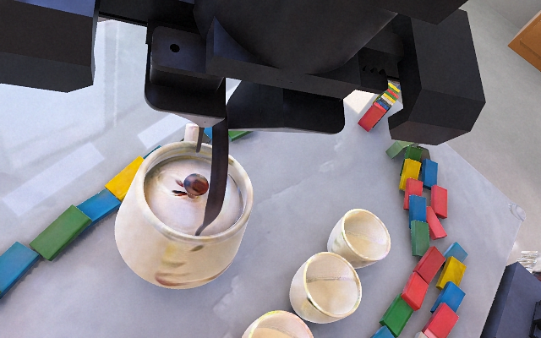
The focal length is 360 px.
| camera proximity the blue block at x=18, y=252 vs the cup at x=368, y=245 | blue block |
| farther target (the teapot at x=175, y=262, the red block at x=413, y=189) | red block |
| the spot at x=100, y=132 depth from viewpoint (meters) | 0.382 |
